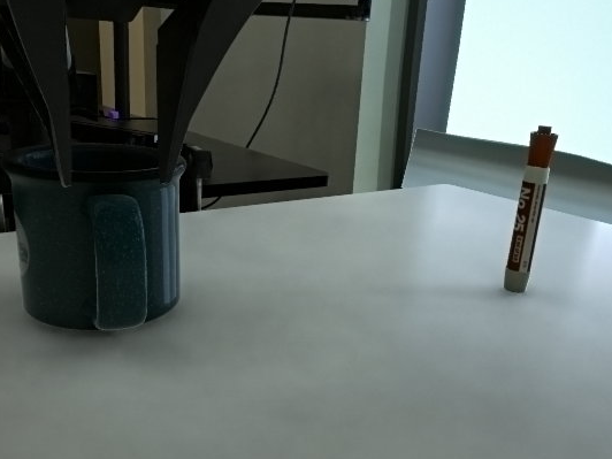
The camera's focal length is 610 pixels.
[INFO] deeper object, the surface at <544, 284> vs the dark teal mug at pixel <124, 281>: The surface at <544, 284>
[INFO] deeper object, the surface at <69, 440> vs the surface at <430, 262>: The surface at <430, 262>
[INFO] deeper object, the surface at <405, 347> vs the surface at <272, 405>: The surface at <405, 347>
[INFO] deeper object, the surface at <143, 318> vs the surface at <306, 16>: The surface at <306, 16>
